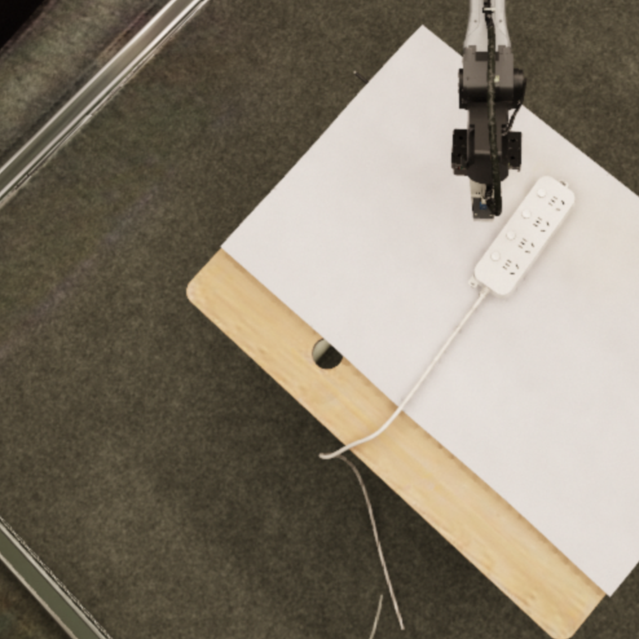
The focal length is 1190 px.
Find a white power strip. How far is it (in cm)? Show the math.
Pixel: (534, 228)
Opposite edges: (505, 226), (541, 252)
Apparent span = √((541 − 505)² + (252 − 226)²) = 44 px
True span ≈ 6.9 cm
Depth = focal length × true span ÷ apparent span = 1190 × 6.9 ÷ 44 = 186.6 cm
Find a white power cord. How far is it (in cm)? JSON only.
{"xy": [387, 577], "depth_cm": 239.9}
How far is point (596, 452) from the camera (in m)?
1.801
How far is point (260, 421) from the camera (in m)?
2.512
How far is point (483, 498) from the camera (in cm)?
181.5
